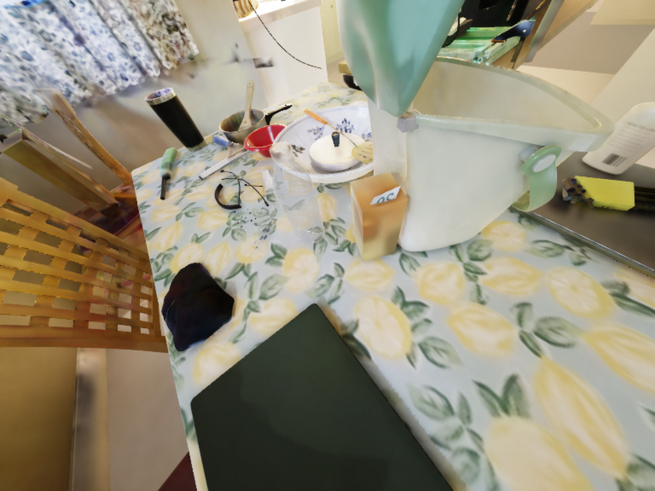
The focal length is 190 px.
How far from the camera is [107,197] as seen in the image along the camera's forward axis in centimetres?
108.4

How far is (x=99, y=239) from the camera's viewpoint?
0.60 metres

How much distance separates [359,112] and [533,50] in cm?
59.2

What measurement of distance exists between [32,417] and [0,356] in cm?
27.8

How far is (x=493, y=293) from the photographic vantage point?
0.29m

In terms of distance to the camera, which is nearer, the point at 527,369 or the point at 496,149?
the point at 496,149

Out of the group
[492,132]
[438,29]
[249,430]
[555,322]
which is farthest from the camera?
[555,322]

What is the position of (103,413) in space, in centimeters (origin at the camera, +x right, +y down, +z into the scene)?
(-106.9, 80.0, 92.5)

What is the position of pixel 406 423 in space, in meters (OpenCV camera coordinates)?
(0.094, 0.213, 0.232)

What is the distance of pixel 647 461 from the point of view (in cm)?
18.9

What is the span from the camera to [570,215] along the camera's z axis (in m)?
0.33

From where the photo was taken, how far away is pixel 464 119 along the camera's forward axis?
166mm

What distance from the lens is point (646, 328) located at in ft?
0.81

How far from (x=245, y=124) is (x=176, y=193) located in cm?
33.6

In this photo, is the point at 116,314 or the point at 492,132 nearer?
the point at 492,132

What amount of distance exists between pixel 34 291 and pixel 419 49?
2.600ft

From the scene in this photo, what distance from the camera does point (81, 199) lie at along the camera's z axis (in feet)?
3.19
